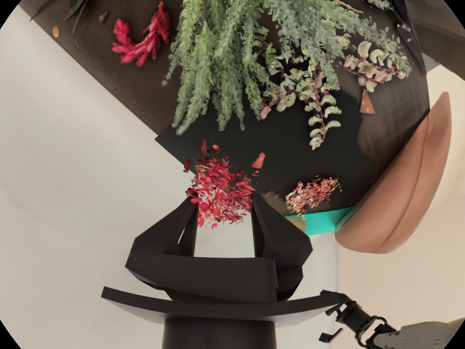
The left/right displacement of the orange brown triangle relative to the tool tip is 20 cm right.
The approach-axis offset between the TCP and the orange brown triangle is 11 cm.
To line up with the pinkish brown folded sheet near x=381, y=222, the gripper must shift right.
